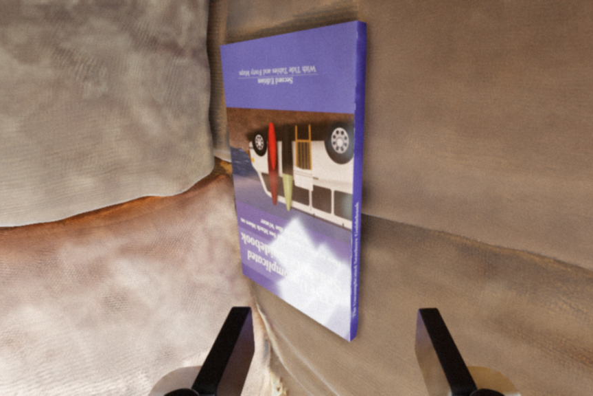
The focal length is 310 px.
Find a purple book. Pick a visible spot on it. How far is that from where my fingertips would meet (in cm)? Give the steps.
Where the fingertips would meet: pixel (334, 318), depth ≈ 12.7 cm
Purple book: pixel (298, 146), depth ≈ 23.8 cm
Forward = object depth - fingertip depth = 23.8 - 12.7 = 11.1 cm
Right of the fingertips ≈ -2.8 cm
Down from the fingertips ≈ -8.8 cm
Total distance = sqrt(forward^2 + right^2 + down^2) = sqrt(11.1^2 + (-2.8)^2 + (-8.8)^2) = 14.4 cm
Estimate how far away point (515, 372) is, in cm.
18.2
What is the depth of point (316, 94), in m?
0.214
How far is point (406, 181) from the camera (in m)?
0.216
